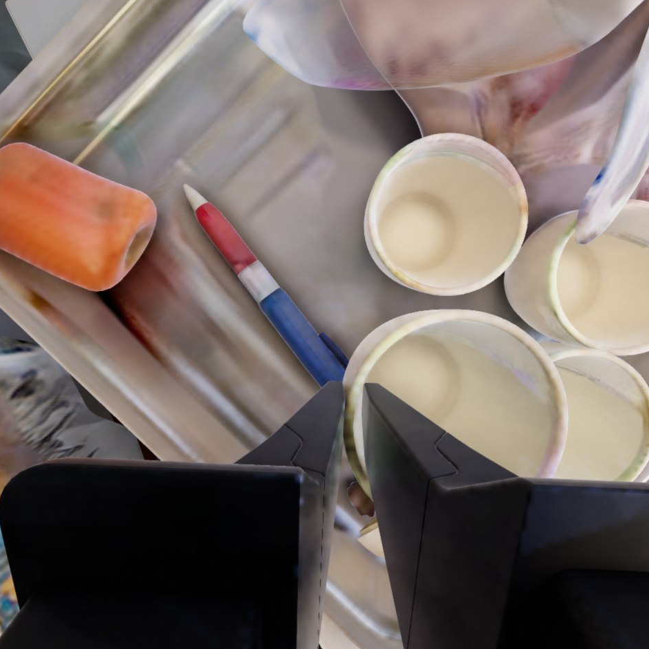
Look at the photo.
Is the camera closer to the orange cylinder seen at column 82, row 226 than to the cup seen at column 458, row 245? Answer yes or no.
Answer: yes
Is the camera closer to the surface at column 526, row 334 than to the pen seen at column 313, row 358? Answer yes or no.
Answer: yes
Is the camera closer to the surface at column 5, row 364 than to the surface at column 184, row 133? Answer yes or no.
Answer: no
